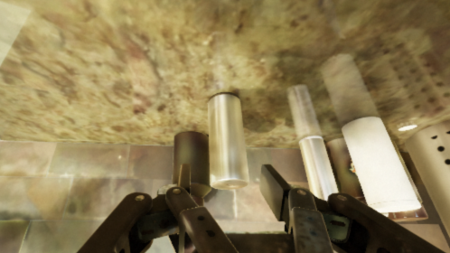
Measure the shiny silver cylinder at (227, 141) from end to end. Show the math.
True span ≈ 8.3 cm
Edges: (226, 92), (229, 189)
Span in the image = √((229 - 226)² + (189 - 92)²) = 97 px
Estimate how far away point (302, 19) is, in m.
0.141
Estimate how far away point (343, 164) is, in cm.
26.6
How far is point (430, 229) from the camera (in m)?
0.274
